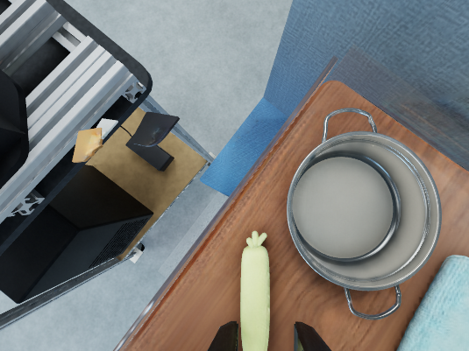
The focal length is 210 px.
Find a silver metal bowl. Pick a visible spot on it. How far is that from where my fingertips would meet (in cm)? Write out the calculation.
Where the fingertips would meet: at (266, 341), depth: about 13.2 cm
Silver metal bowl: at (376, 203), depth: about 16.1 cm
Ahead = object depth - fingertip depth = 16.1 - 13.2 = 2.9 cm
Right of the fingertips: about 8.9 cm
Down from the fingertips: about -8.4 cm
Distance = sqrt(ahead^2 + right^2 + down^2) = sqrt(2.9^2 + 8.9^2 + (-8.4)^2) = 12.6 cm
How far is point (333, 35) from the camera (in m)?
0.217
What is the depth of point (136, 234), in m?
0.640
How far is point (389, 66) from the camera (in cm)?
20.8
